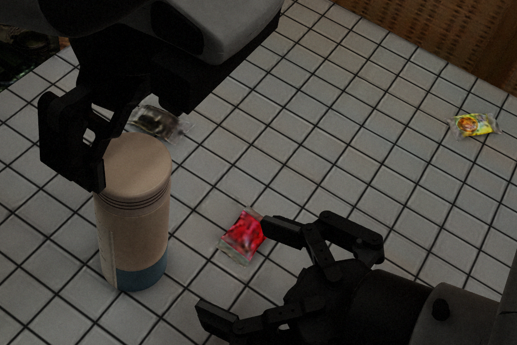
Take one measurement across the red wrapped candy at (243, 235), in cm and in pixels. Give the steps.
True size: about 3.7 cm
Edges: (232, 226), (258, 246)
Size in the image = sqrt((258 - 232)^2 + (246 - 226)^2) = 33 px
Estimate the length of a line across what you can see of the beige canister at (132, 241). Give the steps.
True size: about 6.2 cm
Edges: (98, 244), (168, 239)
Size in the image = sqrt((168 - 98)^2 + (244 - 239)^2) = 70 px
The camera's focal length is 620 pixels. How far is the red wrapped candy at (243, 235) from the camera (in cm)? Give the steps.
Distance from the camera = focal length * true size / size in the image = 620 * 3.7 / 33 = 69.5 cm
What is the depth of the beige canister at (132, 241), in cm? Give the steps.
Distance from the camera = focal length * true size / size in the image = 620 * 6.2 / 70 = 54.9 cm
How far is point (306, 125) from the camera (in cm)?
77.9
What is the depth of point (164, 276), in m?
0.620
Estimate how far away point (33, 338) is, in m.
0.562
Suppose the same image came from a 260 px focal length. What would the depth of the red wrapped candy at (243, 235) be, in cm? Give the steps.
Distance from the camera = focal length * true size / size in the image = 260 * 3.7 / 33 = 29.2 cm
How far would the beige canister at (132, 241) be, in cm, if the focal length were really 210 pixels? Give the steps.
Distance from the camera = focal length * true size / size in the image = 210 * 6.2 / 70 = 18.6 cm
